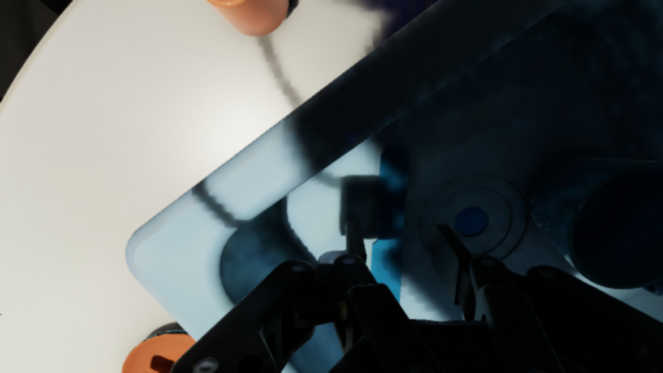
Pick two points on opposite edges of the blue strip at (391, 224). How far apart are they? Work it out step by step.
Real size: about 1.4 cm
Edge pixels: (378, 223), (403, 225)
Apparent size = sqrt((403 - 378)^2 + (225 - 223)^2) = 25 px
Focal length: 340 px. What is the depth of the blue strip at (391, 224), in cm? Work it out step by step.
Distance = focal length * real size / apparent size = 340 * 1.4 / 25 = 19.0 cm
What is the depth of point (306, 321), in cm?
11.9
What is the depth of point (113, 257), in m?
0.245
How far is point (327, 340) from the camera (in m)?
0.184
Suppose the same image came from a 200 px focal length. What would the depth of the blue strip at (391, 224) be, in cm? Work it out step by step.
Distance = focal length * real size / apparent size = 200 * 1.4 / 25 = 11.2 cm
